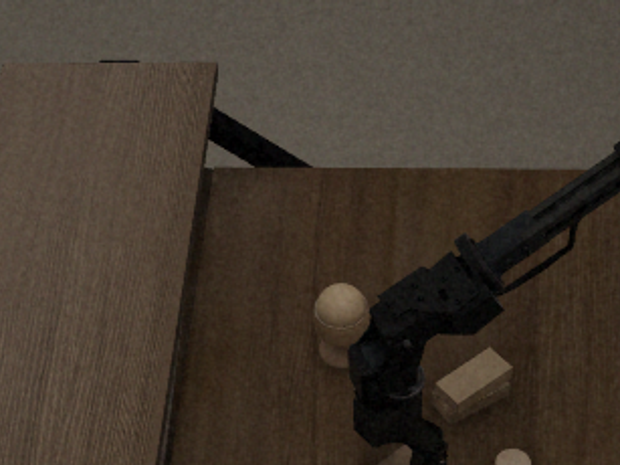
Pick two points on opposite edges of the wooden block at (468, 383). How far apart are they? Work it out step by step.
Real size: about 6.3 cm
Opposite edges: (444, 400), (504, 359)
Size in the image = sqrt((504 - 444)^2 + (400 - 359)^2) = 73 px
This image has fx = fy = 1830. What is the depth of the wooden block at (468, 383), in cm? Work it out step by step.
Depth = focal length * real size / size in the image = 1830 * 6.3 / 73 = 157.9 cm
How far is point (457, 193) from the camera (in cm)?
171.3
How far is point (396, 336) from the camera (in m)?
1.334
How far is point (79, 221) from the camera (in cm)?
156.9
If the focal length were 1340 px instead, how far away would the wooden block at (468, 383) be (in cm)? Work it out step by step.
Depth = focal length * real size / size in the image = 1340 * 6.3 / 73 = 115.6 cm
